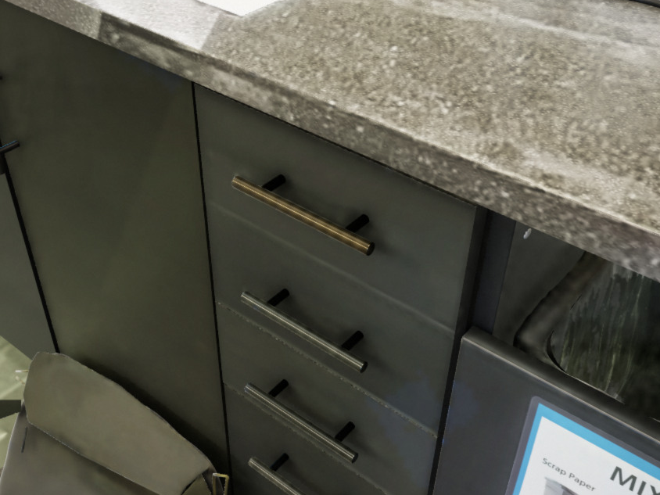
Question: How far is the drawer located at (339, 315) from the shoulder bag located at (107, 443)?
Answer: 52.1 centimetres

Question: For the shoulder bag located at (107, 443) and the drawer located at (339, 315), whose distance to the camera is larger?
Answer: The shoulder bag

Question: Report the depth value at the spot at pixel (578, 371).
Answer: 83.2 centimetres

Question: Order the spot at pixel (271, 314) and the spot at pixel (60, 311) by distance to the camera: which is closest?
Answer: The spot at pixel (271, 314)

